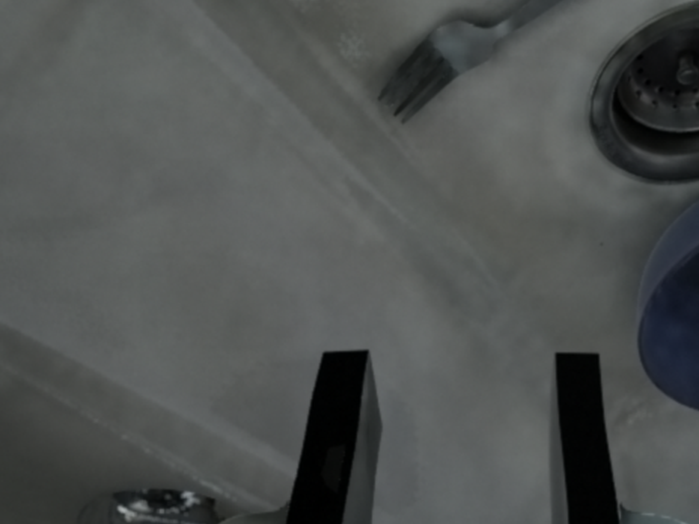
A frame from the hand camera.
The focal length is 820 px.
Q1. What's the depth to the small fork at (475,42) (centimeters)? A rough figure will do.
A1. 38 centimeters

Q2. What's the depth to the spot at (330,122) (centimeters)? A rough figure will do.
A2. 41 centimeters

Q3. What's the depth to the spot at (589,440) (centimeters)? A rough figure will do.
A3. 11 centimeters

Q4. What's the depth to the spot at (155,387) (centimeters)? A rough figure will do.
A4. 28 centimeters

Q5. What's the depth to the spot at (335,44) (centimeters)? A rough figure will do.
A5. 39 centimeters

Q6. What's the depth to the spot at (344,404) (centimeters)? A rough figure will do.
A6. 12 centimeters

